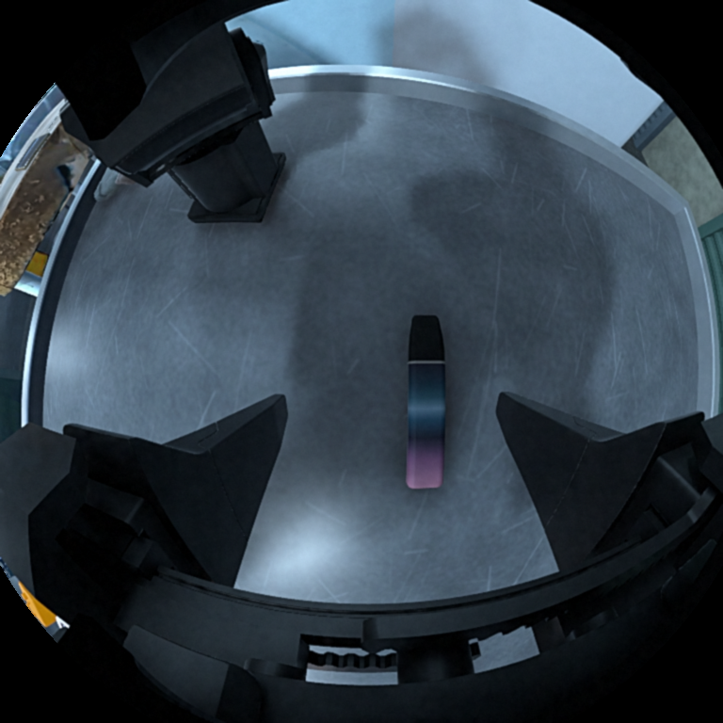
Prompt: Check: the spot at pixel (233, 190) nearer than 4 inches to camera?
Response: No.

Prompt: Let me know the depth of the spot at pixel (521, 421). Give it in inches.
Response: 3.5 inches.

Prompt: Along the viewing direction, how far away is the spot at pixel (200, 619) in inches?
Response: 1.1 inches.

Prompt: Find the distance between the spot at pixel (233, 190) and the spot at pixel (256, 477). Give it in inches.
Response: 6.6 inches.

